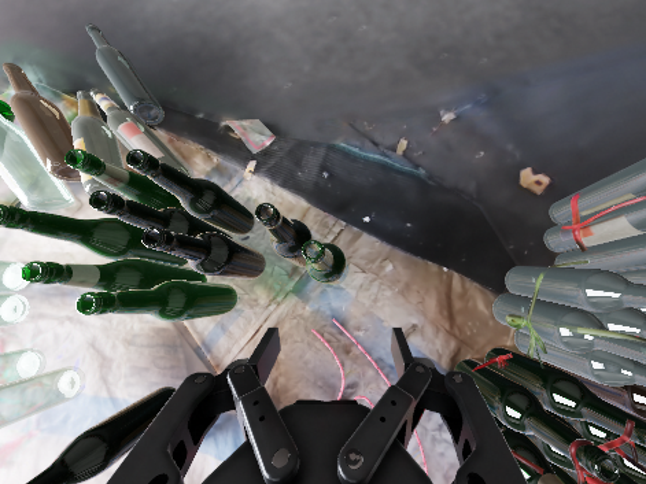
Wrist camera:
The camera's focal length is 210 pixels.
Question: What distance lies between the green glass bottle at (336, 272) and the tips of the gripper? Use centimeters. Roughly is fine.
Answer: 17

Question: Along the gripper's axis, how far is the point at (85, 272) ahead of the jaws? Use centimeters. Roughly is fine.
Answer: 11

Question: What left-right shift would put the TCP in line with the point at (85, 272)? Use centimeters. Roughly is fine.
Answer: left 34

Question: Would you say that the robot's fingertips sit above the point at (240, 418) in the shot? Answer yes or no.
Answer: yes

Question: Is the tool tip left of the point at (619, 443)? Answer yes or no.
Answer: yes

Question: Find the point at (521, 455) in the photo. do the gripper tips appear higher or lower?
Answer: higher

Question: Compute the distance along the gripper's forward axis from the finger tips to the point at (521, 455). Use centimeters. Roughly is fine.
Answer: 4

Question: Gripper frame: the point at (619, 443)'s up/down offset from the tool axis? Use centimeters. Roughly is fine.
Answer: down 17

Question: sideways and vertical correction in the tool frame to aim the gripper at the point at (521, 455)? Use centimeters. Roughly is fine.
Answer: right 25 and down 24

